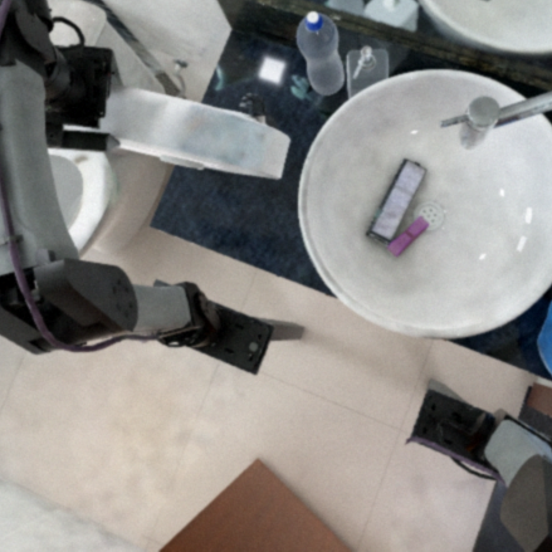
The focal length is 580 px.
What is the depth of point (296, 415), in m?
1.803
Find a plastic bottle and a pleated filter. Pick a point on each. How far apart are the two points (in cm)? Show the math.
Plastic bottle: at (327, 77), depth ≈ 99.8 cm
Pleated filter: at (409, 171), depth ≈ 99.3 cm
Gap in the image plane ≈ 21.5 cm
Depth gap = 99.8 - 99.3 = 0.5 cm
Total distance = sqrt(gap in the image plane^2 + depth gap^2) = sqrt(21.5^2 + 0.5^2) = 21.5 cm
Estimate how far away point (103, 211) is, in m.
1.534
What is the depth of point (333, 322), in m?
1.831
